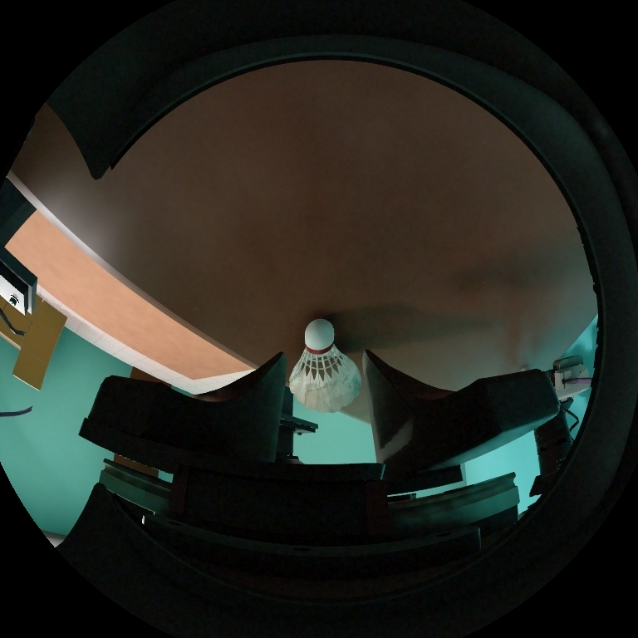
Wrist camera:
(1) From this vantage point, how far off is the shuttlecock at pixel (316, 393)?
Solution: 188 millimeters.
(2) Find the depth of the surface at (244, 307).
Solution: Roughly 173 millimeters from the viewpoint.
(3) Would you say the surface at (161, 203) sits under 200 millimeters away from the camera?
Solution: yep
